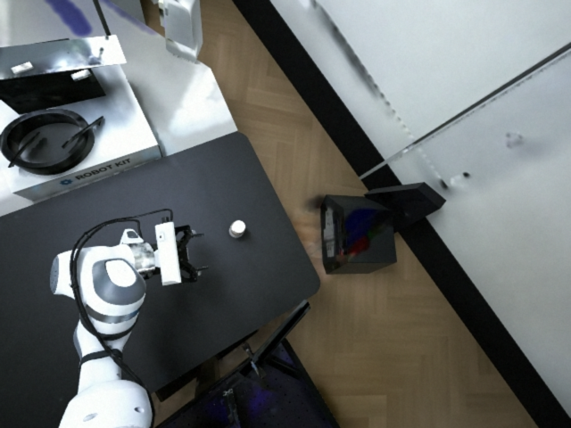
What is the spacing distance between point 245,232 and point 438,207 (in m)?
0.99

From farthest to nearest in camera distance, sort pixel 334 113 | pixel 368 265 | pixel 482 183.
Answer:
1. pixel 334 113
2. pixel 368 265
3. pixel 482 183

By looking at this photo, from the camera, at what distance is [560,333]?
146.8 centimetres

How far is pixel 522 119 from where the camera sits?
1.07 meters

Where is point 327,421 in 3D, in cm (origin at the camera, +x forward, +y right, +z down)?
(99.1, 14.5, 71.1)

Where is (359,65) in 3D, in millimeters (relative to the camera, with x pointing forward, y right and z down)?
(1518, 391, -780)

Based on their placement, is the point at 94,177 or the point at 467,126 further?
the point at 467,126

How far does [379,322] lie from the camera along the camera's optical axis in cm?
189.6

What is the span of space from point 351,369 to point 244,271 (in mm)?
1212

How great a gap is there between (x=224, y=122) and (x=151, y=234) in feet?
1.65

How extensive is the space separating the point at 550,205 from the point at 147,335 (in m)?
1.57

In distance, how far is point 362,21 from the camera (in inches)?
53.70

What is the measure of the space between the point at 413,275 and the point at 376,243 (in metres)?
0.64

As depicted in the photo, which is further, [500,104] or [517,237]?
[517,237]

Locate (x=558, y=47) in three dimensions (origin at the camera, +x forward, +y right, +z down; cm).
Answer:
(88.7, 83.9, -51.0)

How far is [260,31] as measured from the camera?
6.633ft

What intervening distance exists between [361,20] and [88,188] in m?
1.37

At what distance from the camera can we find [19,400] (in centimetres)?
80.2

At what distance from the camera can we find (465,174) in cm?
138.7

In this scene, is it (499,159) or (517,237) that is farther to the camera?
(517,237)

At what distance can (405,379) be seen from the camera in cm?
186.6

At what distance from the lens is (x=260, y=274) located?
103.4cm

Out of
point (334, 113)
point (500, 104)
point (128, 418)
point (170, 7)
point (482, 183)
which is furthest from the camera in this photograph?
point (334, 113)
